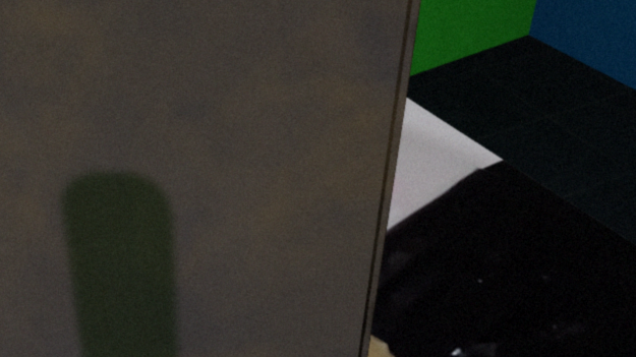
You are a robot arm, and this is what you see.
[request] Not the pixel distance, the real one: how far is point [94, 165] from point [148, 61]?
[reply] 0.014 m
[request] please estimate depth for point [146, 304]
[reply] 0.107 m
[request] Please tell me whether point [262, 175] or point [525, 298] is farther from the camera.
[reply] Point [525, 298]
